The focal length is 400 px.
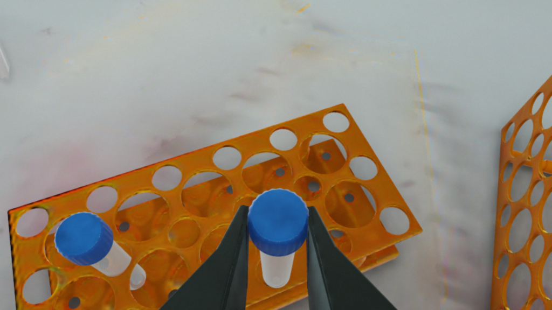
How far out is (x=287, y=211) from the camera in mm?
135

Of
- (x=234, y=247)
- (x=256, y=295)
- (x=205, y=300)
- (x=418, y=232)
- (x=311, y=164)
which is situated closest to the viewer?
(x=205, y=300)

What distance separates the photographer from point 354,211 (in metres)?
0.283

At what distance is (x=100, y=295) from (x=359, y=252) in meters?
0.160

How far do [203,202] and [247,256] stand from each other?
0.154 m

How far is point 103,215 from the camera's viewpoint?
22.8cm

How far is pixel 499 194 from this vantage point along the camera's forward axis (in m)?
0.305

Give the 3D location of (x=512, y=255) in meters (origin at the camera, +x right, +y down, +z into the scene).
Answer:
(0.153, 0.065, 0.259)

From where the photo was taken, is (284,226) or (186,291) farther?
(284,226)

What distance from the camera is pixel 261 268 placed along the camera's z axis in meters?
0.260

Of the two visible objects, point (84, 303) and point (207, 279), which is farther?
point (84, 303)

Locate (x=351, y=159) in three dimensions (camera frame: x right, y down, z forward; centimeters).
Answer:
(4.7, 0.3, 25.3)

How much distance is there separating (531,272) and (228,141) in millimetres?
195

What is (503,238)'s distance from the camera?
0.910ft

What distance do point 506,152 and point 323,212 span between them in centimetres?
17.9

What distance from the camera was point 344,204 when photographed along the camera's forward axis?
0.285 m

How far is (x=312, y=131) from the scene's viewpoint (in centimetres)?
26.3
